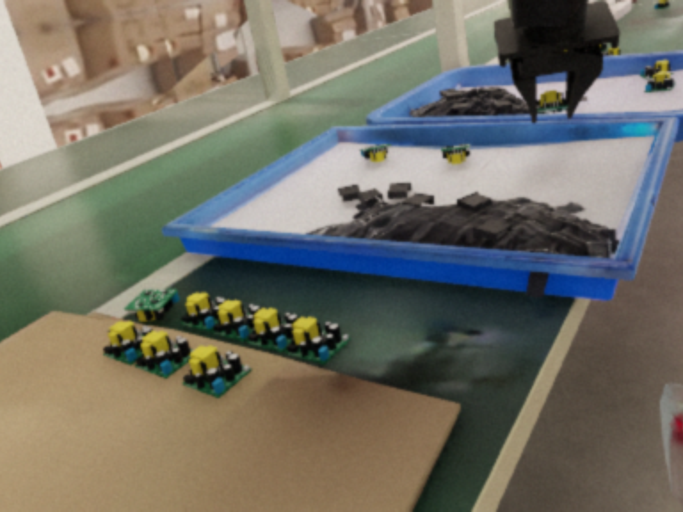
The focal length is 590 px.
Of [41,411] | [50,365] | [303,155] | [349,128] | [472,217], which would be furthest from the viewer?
[349,128]

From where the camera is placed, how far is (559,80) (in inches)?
38.80

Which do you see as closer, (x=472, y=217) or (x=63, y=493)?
(x=63, y=493)

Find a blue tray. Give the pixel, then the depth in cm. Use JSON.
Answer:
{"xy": [443, 264], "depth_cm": 46.2}

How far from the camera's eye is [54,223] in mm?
809

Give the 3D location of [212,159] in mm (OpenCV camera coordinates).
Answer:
(-212, -159, 971)

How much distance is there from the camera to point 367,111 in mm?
1086

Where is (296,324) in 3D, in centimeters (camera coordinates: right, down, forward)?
(-3.2, 4.9, 42.0)

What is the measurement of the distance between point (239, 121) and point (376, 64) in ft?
1.669

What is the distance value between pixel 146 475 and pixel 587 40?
49.2cm

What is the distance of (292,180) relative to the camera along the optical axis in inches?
29.08

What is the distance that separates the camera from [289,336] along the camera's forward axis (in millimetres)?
435

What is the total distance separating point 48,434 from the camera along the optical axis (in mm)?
371

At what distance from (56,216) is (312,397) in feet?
2.070

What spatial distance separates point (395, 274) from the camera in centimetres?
49.1

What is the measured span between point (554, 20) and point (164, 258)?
1.436 ft

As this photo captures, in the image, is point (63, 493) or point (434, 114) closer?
point (63, 493)

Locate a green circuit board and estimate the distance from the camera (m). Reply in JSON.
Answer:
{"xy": [141, 306], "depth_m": 0.489}

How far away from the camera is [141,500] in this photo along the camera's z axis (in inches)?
12.12
